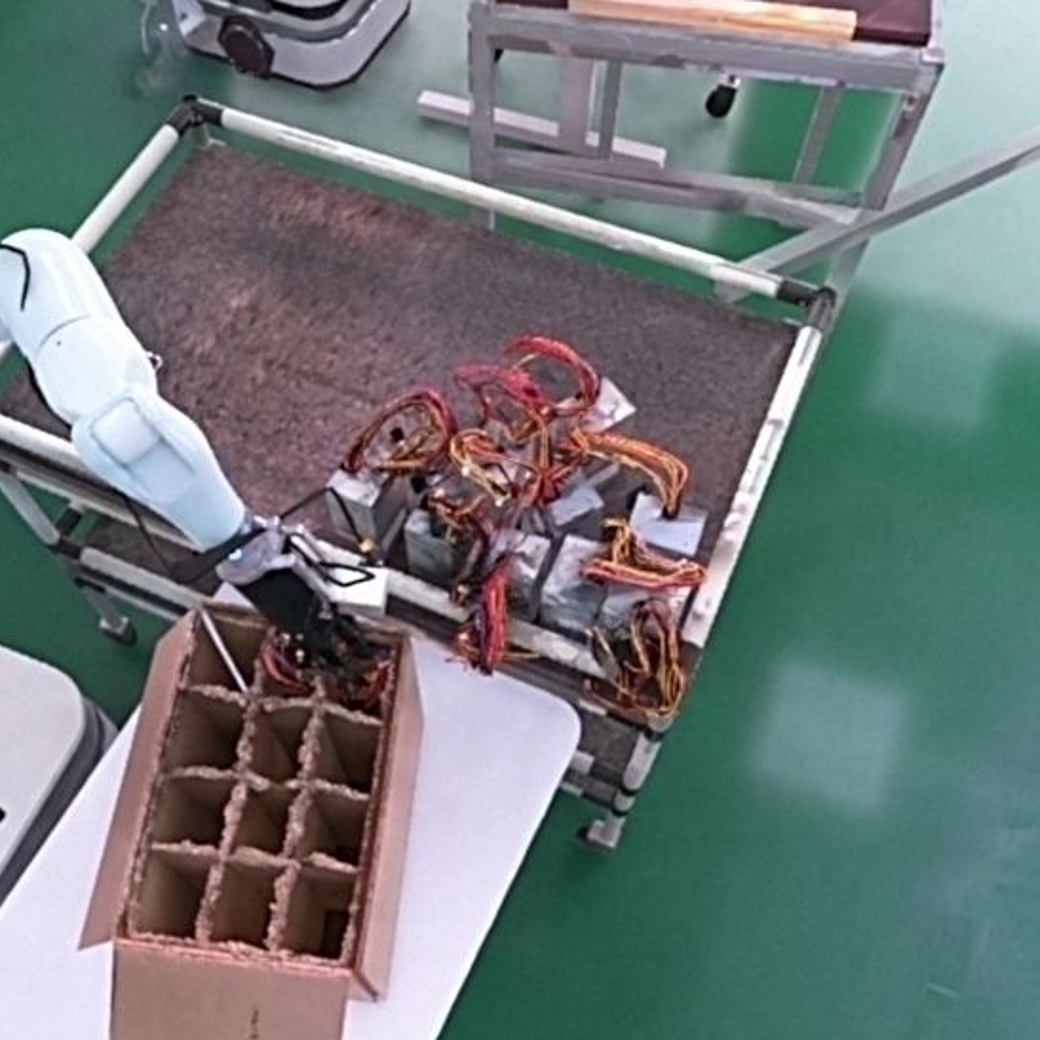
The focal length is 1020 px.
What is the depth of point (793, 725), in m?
2.05
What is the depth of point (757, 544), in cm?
223.4
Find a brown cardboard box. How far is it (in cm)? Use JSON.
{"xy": [246, 871], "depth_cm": 119.3}
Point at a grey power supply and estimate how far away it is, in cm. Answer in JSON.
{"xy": [592, 569], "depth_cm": 112.9}
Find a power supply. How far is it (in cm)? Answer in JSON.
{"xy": [668, 521], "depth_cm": 121.7}
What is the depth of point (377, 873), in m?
1.11
